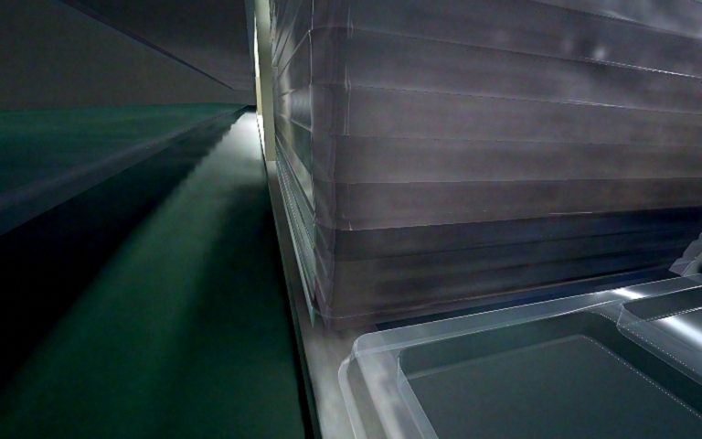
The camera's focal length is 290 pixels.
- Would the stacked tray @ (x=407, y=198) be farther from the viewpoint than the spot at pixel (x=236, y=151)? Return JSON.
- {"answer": false}
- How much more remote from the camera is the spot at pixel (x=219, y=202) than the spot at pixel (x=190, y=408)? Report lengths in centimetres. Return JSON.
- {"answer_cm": 29.2}
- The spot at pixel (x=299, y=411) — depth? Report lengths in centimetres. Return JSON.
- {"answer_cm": 14.8}
